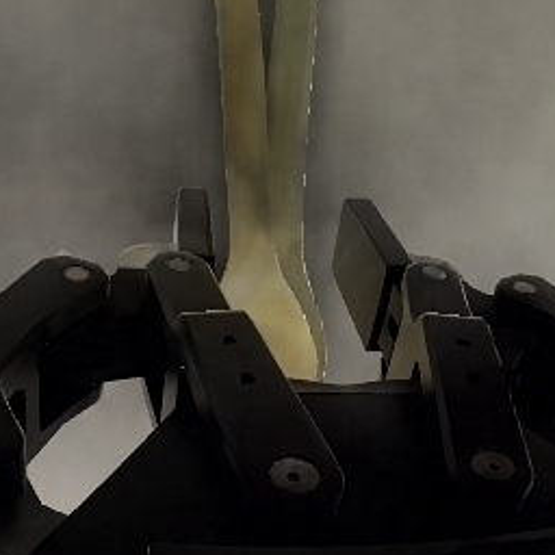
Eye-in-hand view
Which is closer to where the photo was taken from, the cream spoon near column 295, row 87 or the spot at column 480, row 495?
spot at column 480, row 495

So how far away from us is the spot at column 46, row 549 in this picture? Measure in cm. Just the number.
7.1

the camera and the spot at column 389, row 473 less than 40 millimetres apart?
No

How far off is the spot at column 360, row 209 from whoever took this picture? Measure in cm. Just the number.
16.5

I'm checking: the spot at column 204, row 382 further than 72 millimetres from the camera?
Yes

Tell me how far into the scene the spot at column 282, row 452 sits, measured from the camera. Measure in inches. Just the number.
3.2

